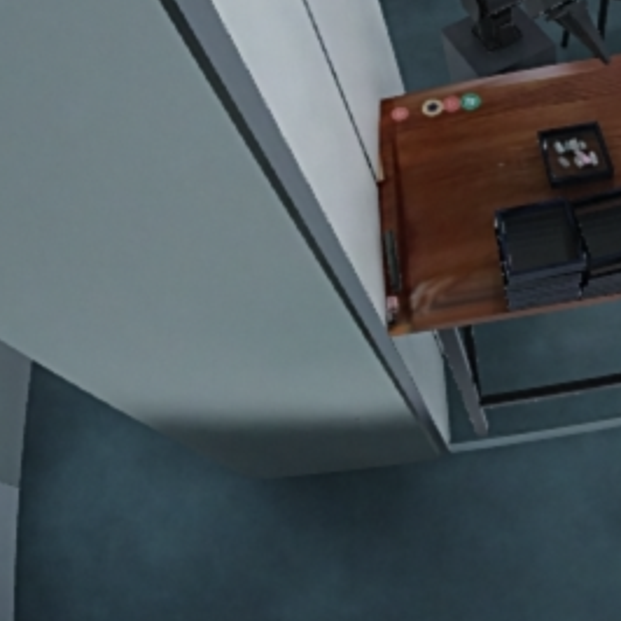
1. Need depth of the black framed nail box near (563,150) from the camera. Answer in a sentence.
The distance between the lens and the black framed nail box near (563,150) is 0.89 metres.
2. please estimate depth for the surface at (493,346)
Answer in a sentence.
From the viewpoint of this photo, the surface at (493,346) is 1.59 metres away.
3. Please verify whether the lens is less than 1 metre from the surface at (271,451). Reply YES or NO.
NO
